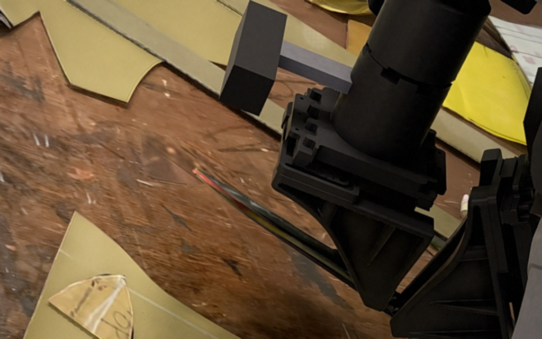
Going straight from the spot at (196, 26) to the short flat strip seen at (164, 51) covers 7.4 cm.
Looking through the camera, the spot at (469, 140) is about 137.3 cm away.
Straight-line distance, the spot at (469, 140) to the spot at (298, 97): 47.8 cm.
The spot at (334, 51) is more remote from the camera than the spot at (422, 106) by 48.7 cm.
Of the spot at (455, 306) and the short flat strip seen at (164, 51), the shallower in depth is the spot at (455, 306).
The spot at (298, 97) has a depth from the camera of 92.5 cm.
